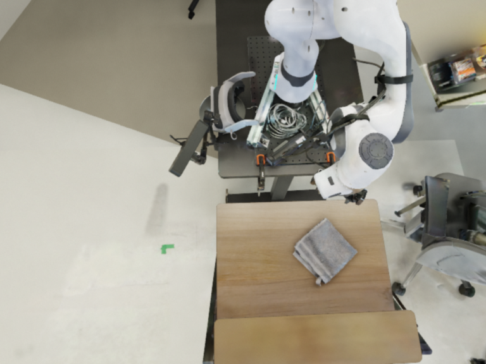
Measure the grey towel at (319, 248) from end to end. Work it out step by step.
Real size: about 17.2 cm
Endpoints: (306, 234), (339, 270)
Size in pixels = sqrt((339 - 306)^2 + (270 - 234)^2) = 49 px
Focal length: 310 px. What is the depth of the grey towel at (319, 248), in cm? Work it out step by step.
Depth = focal length * real size / size in pixels = 310 * 17.2 / 49 = 108.8 cm
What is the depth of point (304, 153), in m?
1.19
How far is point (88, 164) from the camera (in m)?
1.98
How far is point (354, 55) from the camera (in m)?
1.36
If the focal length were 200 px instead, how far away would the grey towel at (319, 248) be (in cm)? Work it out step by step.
Depth = focal length * real size / size in pixels = 200 * 17.2 / 49 = 70.2 cm
